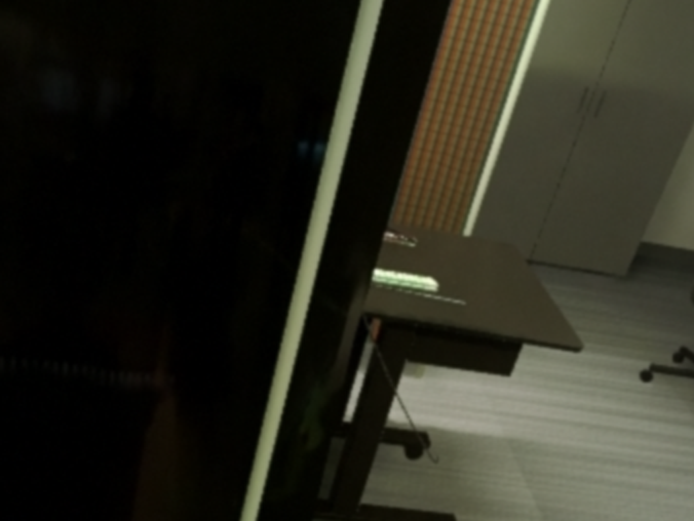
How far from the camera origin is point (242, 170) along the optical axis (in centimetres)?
140.8

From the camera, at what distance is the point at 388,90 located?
1424 millimetres

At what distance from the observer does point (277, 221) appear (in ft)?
4.82

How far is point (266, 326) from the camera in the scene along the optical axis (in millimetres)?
1563

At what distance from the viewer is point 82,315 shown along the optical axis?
1.48 m

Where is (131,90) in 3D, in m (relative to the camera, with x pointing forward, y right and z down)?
(1.319, -0.344, -0.267)

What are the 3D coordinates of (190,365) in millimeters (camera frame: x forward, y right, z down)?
(1561, -303, 203)

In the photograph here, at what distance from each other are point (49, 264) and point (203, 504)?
627 mm

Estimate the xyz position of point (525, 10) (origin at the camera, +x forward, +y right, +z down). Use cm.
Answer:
(288.2, 58.1, -81.7)

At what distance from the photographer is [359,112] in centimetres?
141.8

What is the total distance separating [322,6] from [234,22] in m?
0.14

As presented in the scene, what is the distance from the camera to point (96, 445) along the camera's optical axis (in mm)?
1606

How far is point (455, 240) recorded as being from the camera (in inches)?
101.72

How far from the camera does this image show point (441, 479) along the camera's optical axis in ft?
9.42

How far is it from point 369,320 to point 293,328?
1188 mm
